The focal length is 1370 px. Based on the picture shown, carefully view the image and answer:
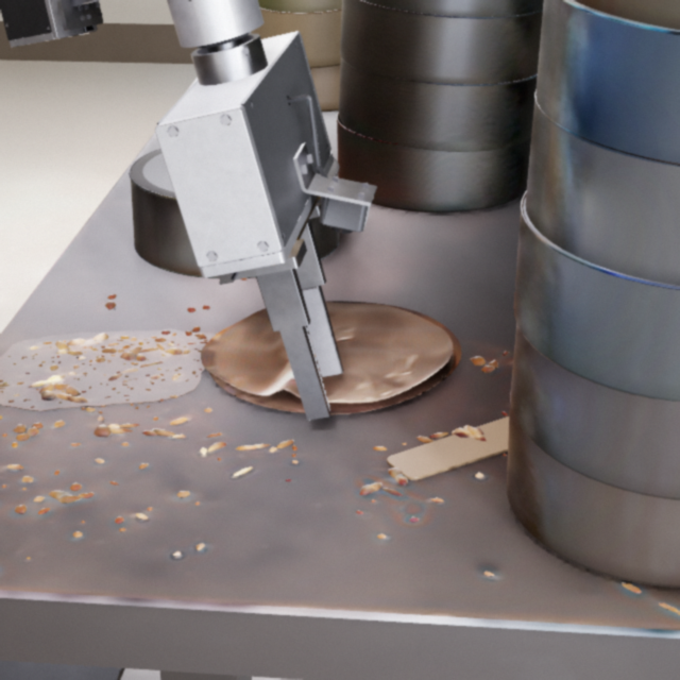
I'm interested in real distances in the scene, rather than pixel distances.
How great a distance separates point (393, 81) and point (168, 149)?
1.391ft

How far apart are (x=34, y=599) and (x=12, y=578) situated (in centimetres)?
1.8

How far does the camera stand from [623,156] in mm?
538

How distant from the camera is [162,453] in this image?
73.3 centimetres

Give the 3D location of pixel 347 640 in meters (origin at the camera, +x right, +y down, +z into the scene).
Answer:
(0.004, 0.134, 0.611)

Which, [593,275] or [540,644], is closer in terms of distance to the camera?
[593,275]

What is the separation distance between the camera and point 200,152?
630mm

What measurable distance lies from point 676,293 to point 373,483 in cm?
21.2

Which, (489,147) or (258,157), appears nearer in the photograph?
(258,157)

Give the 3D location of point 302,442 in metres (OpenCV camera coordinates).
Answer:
(-0.020, 0.056, 0.743)

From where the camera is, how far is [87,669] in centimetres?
123.6

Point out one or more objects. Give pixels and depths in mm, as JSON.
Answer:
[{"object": "flat beige stick", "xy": [408, 461], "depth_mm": 719}]

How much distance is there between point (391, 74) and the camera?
102.3 cm

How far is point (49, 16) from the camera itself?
116.1 centimetres

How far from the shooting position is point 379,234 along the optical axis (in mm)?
1027

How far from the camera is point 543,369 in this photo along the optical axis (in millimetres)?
610

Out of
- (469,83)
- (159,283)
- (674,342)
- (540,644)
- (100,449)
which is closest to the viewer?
(674,342)

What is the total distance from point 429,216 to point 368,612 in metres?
0.507
